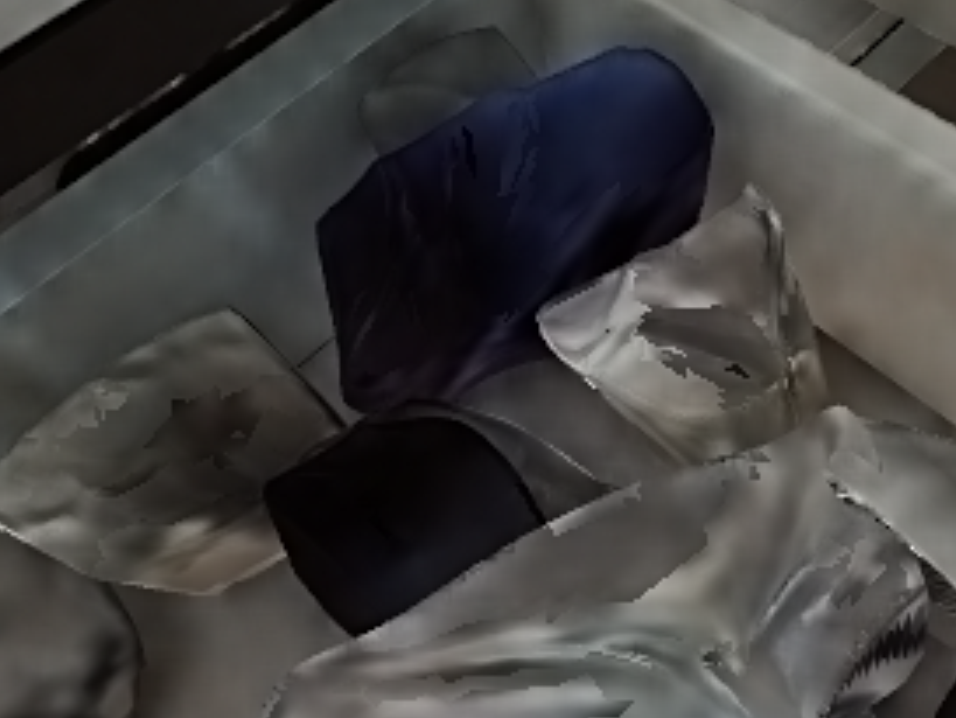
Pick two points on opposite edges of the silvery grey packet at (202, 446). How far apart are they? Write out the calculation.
True size ≈ 5.1 cm
Endpoints: (79, 570), (288, 361)
Apparent size = √((288 - 79)² + (570 - 361)²) = 296 px
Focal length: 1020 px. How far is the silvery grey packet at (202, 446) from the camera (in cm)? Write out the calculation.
Distance from the camera = focal length × true size / apparent size = 1020 × 5.1 / 296 = 17.6 cm
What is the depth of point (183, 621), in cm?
21.0
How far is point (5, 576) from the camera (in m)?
0.18
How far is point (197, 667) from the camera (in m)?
0.20
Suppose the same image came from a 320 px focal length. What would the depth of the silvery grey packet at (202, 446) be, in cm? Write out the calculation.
Distance from the camera = focal length × true size / apparent size = 320 × 5.1 / 296 = 5.5 cm
